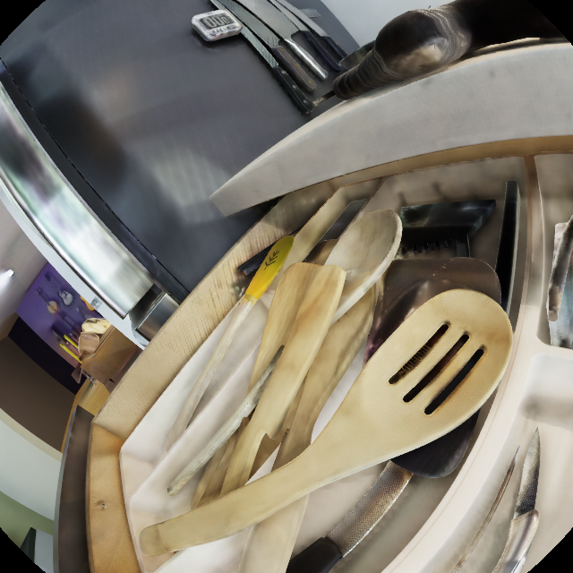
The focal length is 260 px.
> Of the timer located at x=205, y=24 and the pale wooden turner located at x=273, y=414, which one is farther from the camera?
timer
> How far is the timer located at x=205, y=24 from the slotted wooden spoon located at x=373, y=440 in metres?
0.551
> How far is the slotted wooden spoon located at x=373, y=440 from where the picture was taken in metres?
0.093
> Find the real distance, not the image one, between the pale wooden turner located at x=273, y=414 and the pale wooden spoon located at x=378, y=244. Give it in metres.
0.132
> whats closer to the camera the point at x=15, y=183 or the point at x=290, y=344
point at x=290, y=344
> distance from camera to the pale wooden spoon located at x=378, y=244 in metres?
0.172
